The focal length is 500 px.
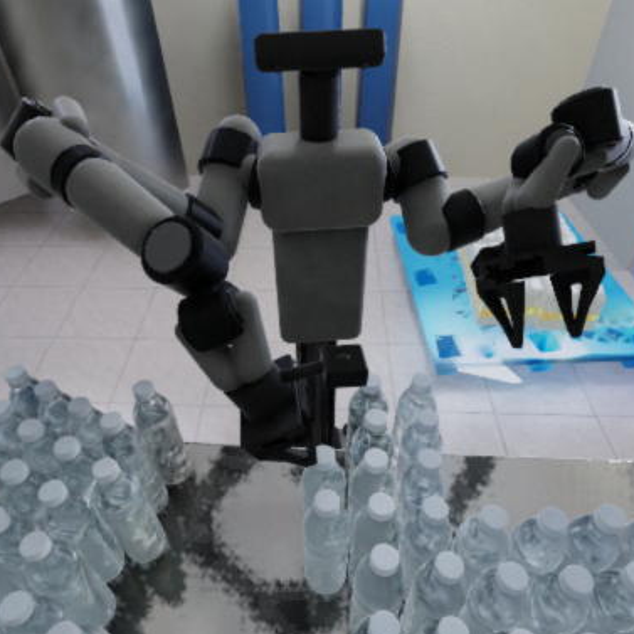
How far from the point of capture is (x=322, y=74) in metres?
0.724

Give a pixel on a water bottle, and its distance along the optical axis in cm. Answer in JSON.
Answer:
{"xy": [132, 501], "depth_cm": 59.4}

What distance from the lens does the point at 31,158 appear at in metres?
0.509

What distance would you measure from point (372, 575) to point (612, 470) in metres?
0.519

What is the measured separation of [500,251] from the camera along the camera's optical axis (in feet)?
2.006

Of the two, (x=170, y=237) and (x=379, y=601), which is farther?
(x=379, y=601)

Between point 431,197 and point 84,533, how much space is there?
67.6cm

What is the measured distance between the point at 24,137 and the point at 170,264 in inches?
9.17

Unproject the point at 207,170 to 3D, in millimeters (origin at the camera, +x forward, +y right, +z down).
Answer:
(796, -173, -229)

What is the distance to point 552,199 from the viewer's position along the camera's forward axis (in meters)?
0.527

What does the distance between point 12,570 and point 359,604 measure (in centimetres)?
39.9

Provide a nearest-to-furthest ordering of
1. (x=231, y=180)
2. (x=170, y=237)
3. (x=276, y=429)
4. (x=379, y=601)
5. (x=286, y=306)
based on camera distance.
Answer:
(x=170, y=237)
(x=276, y=429)
(x=379, y=601)
(x=231, y=180)
(x=286, y=306)

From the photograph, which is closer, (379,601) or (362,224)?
(379,601)

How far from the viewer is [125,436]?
635 millimetres

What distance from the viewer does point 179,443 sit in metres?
0.737

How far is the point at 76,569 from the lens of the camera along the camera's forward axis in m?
0.536

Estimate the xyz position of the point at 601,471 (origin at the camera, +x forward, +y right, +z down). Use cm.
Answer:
(80.1, 45.8, 25.0)

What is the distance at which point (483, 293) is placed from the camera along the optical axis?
1.853 feet
